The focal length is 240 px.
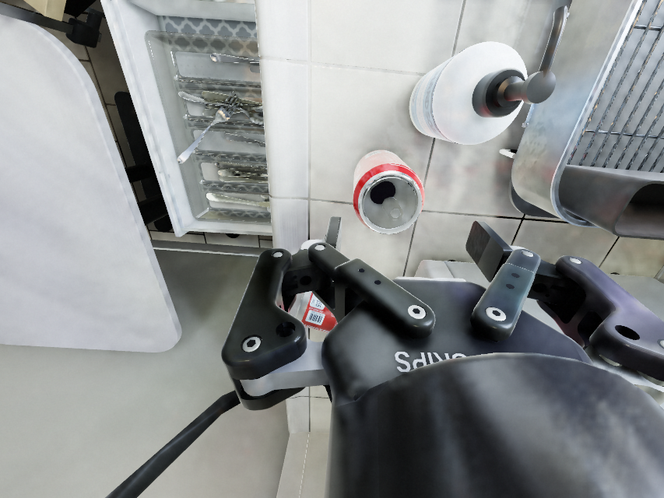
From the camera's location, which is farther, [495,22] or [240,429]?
[240,429]

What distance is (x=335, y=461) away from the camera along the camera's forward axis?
0.049m

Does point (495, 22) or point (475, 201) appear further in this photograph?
point (475, 201)

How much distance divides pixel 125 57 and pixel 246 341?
55.7 cm

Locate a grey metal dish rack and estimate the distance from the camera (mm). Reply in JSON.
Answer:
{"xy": [590, 30], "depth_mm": 158}

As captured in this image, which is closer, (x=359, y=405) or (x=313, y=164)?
(x=359, y=405)

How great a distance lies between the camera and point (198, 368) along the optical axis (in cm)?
80.3

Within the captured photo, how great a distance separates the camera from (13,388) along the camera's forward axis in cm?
76.1

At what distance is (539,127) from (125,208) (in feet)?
2.494

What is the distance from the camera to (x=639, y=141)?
232 mm

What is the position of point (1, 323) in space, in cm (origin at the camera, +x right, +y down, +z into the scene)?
(-95.2, 21.9, 83.4)

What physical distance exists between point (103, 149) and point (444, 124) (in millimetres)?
660

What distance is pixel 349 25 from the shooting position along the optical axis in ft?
0.810

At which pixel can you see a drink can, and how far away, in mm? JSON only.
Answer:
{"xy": [394, 198], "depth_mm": 206}

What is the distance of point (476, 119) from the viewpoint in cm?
16.4

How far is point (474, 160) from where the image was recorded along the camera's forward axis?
0.290 meters

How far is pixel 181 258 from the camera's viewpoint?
136.4 cm

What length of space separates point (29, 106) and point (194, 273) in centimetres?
82.3

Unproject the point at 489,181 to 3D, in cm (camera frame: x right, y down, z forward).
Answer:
(21.1, -8.9, 30.0)
